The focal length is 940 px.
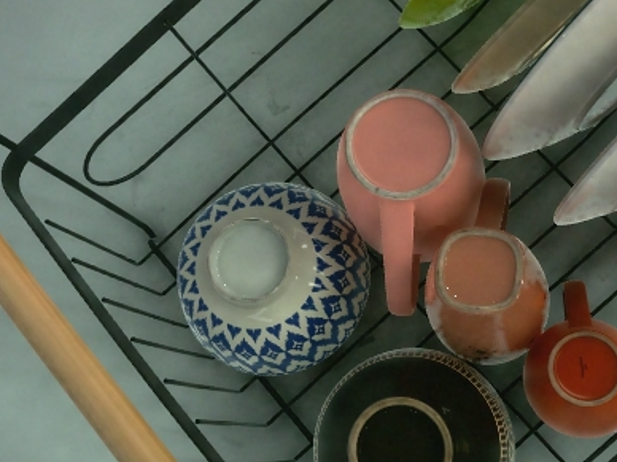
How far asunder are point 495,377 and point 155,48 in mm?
318

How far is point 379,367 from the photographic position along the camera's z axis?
50.2 centimetres

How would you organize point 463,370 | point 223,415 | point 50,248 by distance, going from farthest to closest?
1. point 223,415
2. point 463,370
3. point 50,248

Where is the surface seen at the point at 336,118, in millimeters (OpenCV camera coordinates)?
(18, -73, 611)

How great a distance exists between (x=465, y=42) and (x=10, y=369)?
14.34 inches

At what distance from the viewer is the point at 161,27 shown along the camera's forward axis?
0.483m

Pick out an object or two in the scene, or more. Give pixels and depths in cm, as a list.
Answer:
- plate (605, 61): 42.0 cm
- black dish rack (7, 275): 41.3 cm
- orange mug (603, 392): 46.0 cm
- bowl (452, 431): 47.0 cm

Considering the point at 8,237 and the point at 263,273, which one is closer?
the point at 263,273

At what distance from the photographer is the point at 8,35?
679 mm

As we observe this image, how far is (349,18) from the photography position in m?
0.625

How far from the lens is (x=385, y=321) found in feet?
1.885

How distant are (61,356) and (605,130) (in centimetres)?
35.3

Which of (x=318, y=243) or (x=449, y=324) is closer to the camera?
(x=449, y=324)

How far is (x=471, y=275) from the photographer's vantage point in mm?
458

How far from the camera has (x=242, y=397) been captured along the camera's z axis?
58.4cm

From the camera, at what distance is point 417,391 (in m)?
0.480

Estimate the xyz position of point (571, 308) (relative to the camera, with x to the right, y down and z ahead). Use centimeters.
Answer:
(13.9, 4.1, 49.0)

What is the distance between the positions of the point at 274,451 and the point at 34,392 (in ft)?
0.540
